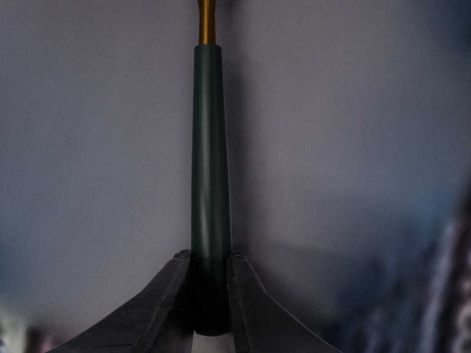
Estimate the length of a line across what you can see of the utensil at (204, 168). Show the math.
Actual size ≈ 1.2 cm
Edges: (190, 168), (228, 168)
Size in pixels = 228 - 190 = 38 px
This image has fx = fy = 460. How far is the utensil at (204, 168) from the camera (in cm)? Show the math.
Depth = focal length × actual size / size in pixels = 460 × 1.2 / 38 = 14.5 cm
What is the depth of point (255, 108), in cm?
16.5
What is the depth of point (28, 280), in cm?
16.9
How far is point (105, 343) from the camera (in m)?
0.079
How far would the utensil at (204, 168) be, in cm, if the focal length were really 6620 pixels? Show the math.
Depth = focal length × actual size / size in pixels = 6620 × 1.2 / 38 = 209.1 cm
